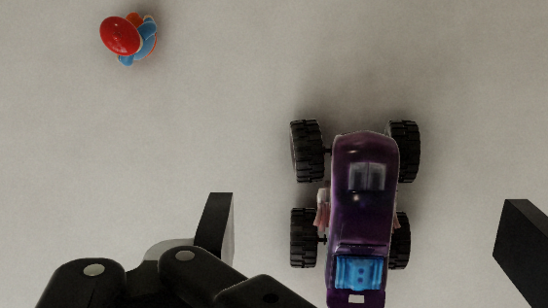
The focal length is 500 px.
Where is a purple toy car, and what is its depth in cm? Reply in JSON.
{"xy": [376, 222], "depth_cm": 18.8}
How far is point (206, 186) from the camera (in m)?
0.23
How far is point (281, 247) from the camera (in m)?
0.24
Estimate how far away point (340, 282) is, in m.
0.20
